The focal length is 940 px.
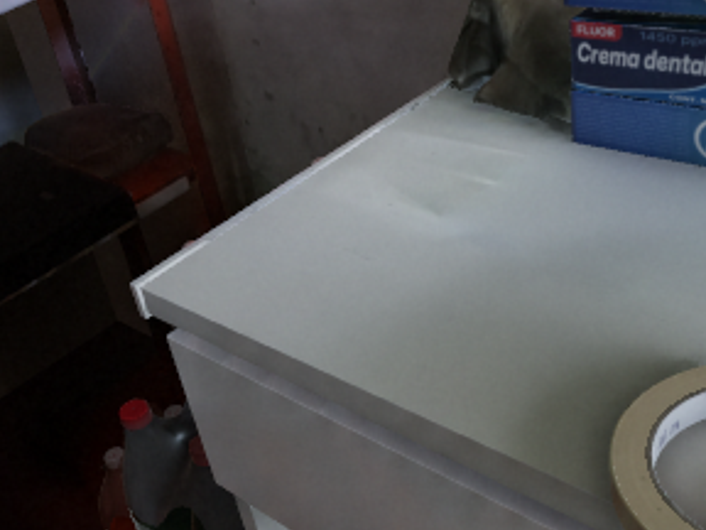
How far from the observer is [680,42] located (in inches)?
18.69

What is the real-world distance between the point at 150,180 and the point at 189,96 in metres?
0.136

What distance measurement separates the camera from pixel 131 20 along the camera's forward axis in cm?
151.1

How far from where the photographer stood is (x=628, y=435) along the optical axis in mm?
329

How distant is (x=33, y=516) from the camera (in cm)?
167.2

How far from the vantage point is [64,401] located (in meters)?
1.948

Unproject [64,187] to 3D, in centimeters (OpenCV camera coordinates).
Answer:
(-40.8, -10.9, 129.7)

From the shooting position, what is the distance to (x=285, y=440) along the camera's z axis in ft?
1.496

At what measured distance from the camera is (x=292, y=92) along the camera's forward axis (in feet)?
4.390

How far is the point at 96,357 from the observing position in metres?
2.067

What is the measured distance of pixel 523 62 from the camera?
23.15 inches

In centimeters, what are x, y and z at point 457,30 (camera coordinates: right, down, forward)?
(11.8, -27.1, 109.6)

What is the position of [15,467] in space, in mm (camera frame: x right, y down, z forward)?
(-663, 397, 1793)
